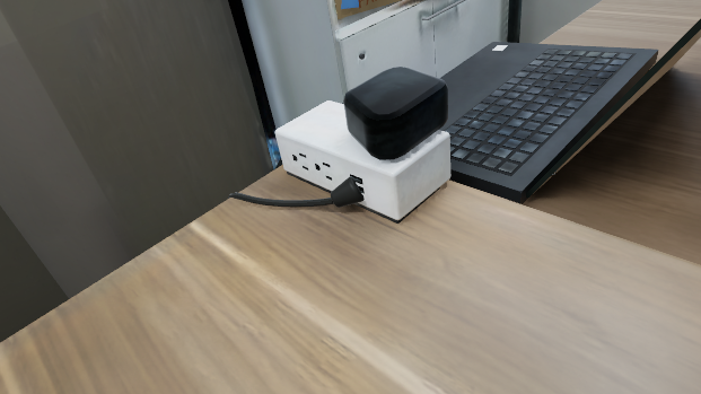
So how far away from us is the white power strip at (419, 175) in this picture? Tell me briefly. The depth is 37.0cm.
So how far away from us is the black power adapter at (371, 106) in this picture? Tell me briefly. The depth is 35.4cm.
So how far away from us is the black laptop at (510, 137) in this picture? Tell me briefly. The depth is 49.3cm.
